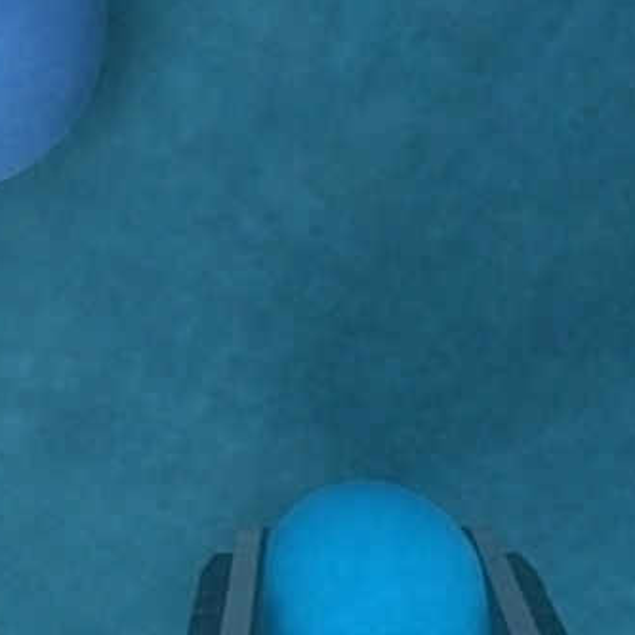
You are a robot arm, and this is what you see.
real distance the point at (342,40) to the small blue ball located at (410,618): 110 mm
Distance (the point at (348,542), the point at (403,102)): 90 mm
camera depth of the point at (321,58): 115 mm
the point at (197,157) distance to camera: 122 mm
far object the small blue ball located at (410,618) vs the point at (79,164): The point at (79,164)
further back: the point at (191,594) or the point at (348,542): The point at (191,594)
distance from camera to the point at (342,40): 114 mm
